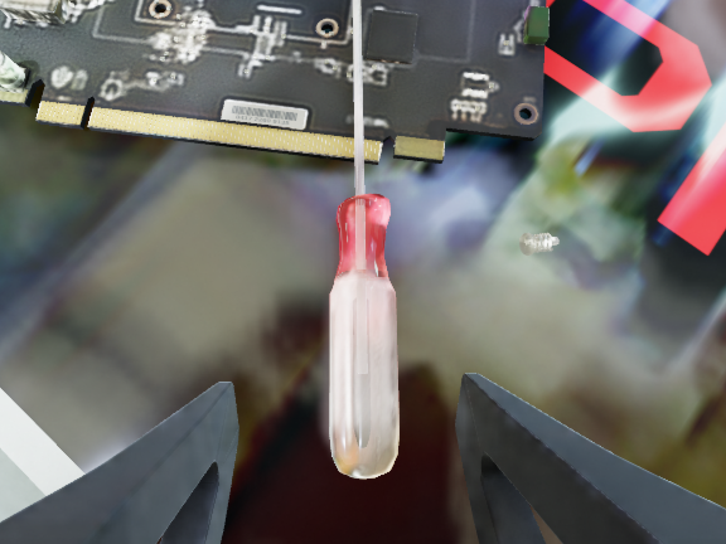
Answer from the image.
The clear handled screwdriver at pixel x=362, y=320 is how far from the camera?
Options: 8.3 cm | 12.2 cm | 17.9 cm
8.3 cm
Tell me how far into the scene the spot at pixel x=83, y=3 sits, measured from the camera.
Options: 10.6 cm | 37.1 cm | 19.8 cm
10.6 cm
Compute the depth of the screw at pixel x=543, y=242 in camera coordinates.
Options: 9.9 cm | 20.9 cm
9.9 cm
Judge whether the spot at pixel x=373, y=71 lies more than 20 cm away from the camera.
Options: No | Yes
No
